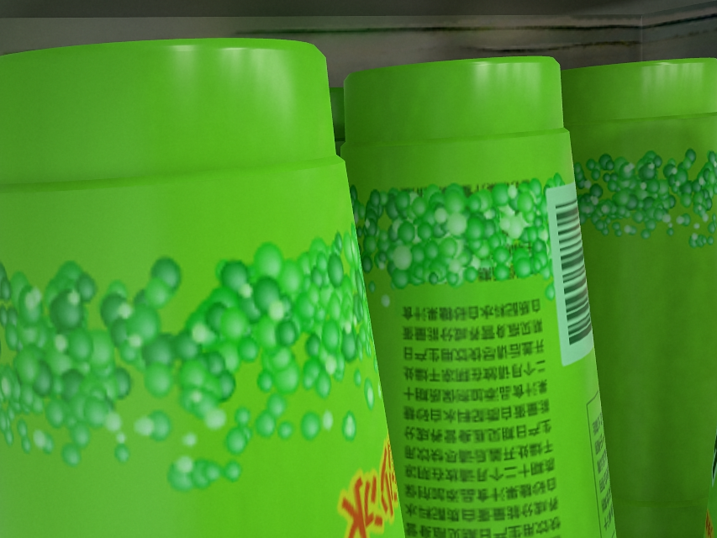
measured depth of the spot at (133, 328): 9.5 centimeters
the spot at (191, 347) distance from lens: 9.6 centimeters
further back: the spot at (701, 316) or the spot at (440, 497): The spot at (701, 316)
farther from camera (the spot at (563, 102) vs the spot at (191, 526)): The spot at (563, 102)
